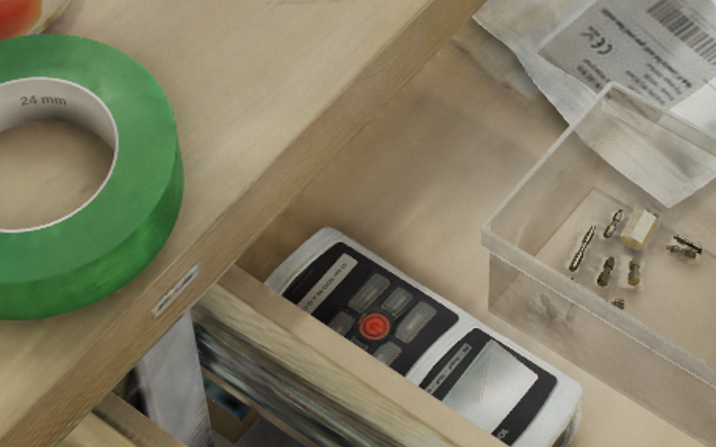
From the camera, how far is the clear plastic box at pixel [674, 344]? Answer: 78.6 cm
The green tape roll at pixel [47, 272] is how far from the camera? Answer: 69.5 cm
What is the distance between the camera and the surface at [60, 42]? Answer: 75.9 cm
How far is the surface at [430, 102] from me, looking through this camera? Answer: 96.0 cm
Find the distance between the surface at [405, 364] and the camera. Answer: 83.7 cm
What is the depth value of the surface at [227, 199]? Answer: 74.5 cm
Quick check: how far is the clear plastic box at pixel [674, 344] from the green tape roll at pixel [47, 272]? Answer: 26.1 cm
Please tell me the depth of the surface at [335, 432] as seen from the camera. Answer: 81.0 cm
